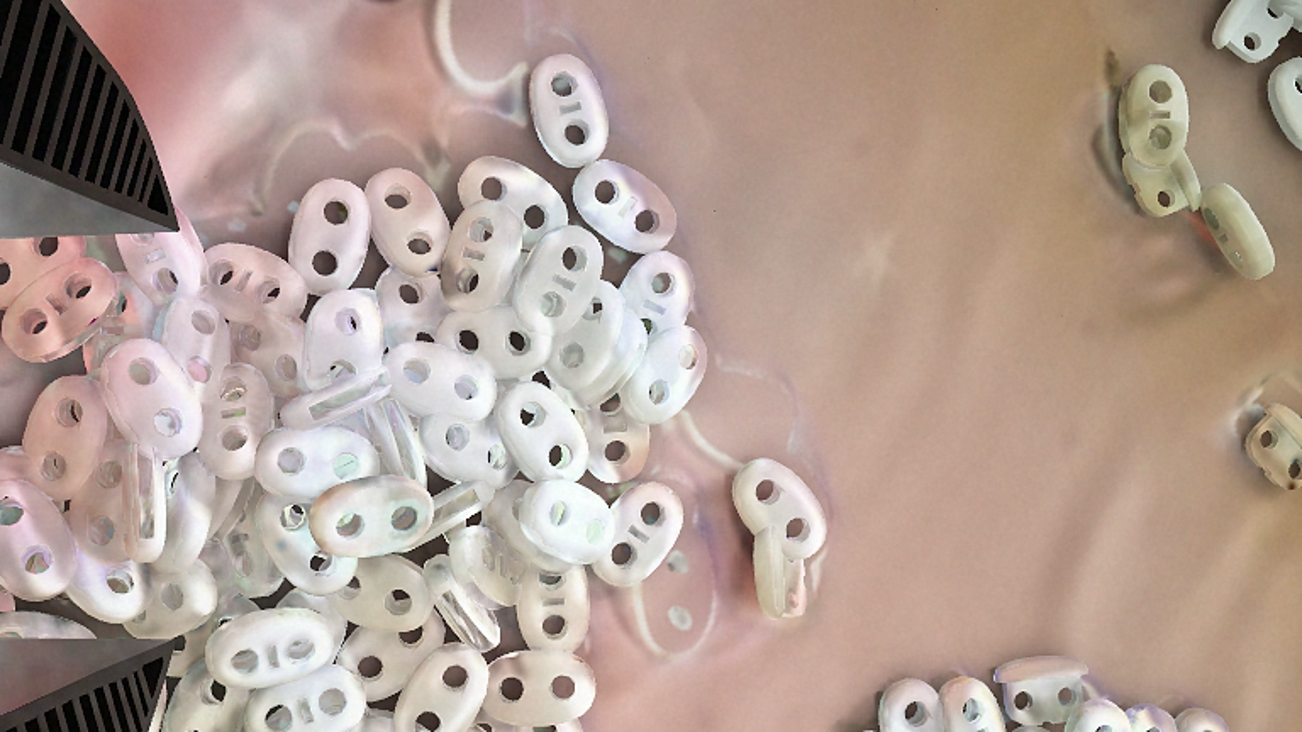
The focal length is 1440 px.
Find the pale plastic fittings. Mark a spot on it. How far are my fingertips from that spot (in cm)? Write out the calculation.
Where the fingertips would meet: pixel (91, 435), depth ≈ 18.1 cm
Pale plastic fittings: pixel (165, 409), depth ≈ 26.3 cm
Ahead = object depth − fingertip depth = 26.3 − 18.1 = 8.2 cm
Right of the fingertips ≈ -1.8 cm
Down from the fingertips ≈ -0.1 cm
Total distance = √(ahead² + right² + down²) = √(8.2² + (-1.8)² + (-0.1)²) = 8.4 cm
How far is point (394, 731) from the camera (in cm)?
27.9
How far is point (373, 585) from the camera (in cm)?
27.7
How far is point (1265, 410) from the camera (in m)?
0.326
